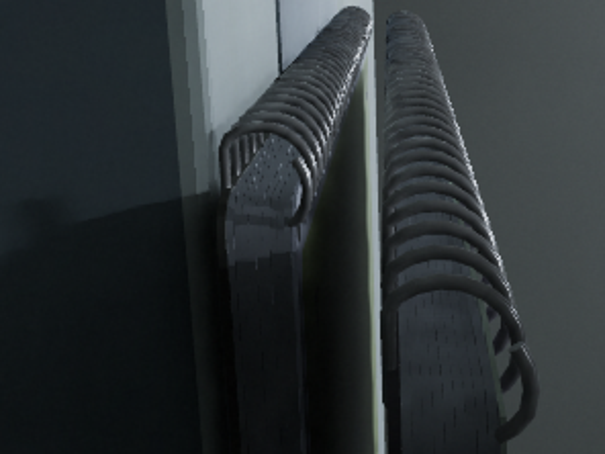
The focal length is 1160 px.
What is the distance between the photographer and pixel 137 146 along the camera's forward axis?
0.133 metres

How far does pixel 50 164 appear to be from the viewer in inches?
5.30

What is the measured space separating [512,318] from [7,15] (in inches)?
2.84

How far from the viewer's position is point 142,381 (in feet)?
0.460

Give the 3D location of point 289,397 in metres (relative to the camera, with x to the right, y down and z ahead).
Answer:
(-0.002, 0.019, 0.132)

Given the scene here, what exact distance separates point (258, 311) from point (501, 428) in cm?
5.2

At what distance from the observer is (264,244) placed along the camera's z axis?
12.8 centimetres

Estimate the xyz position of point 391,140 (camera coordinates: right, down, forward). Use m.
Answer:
(0.011, -0.011, 0.147)

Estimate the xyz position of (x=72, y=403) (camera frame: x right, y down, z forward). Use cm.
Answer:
(-2.8, 2.1, 14.2)

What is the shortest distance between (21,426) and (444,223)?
6.8cm

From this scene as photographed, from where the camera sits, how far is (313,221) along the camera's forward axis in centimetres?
15.1

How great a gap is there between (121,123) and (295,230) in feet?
0.076

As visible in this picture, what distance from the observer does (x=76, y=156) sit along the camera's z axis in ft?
0.440

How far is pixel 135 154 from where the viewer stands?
13.3cm

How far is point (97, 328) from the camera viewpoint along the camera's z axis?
0.139 meters

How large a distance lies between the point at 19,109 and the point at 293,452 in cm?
4.9

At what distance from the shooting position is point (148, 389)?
0.140m
